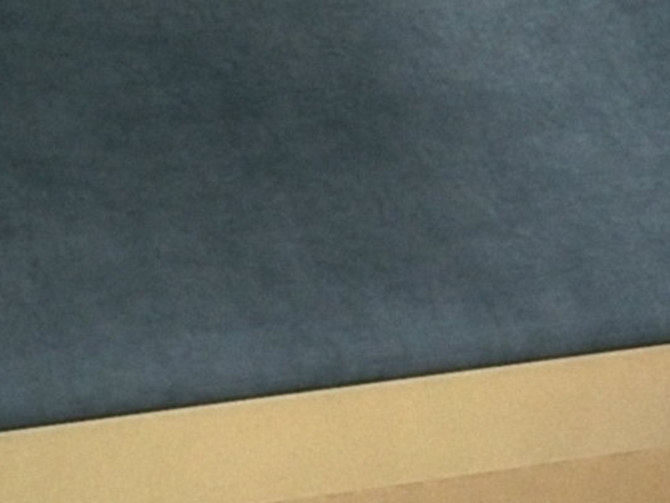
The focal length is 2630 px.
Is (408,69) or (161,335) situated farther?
(408,69)

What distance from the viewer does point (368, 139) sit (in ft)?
1.514

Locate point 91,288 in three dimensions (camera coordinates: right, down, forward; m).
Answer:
(-0.039, 0.006, 0.423)

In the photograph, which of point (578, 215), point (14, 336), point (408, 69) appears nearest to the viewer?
point (14, 336)

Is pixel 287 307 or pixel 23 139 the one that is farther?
pixel 23 139

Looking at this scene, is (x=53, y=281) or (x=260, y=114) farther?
(x=260, y=114)

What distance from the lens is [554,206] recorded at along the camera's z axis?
1.481 feet

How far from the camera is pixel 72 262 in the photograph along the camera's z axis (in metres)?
0.428

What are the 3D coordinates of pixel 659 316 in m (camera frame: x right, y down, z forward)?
(0.053, 0.011, 0.432)

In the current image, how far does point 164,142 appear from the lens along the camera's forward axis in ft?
1.494

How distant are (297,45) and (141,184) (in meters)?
0.052

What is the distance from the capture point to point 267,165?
0.453 m

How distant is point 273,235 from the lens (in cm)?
43.8

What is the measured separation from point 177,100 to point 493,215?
0.061m

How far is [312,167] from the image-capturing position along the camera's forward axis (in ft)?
1.488

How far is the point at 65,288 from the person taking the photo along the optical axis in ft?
1.387

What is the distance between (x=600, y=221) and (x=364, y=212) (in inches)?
1.59

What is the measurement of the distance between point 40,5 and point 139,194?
5.8 centimetres

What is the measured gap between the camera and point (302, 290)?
1.404ft

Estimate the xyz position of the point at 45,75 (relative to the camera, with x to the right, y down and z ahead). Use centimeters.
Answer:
(-5.1, -3.1, 46.7)

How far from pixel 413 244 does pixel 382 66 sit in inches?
2.00

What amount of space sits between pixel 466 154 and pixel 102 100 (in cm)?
6.4

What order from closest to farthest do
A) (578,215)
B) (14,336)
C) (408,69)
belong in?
1. (14,336)
2. (578,215)
3. (408,69)
